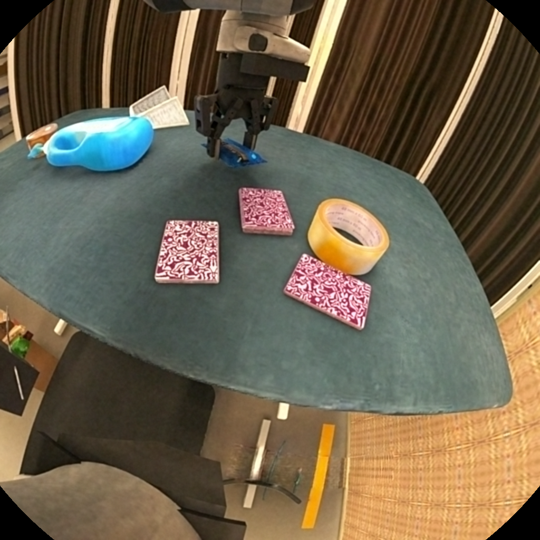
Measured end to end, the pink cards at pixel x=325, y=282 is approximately 90 mm.
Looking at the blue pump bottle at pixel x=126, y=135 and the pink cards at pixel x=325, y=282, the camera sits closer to the pink cards.
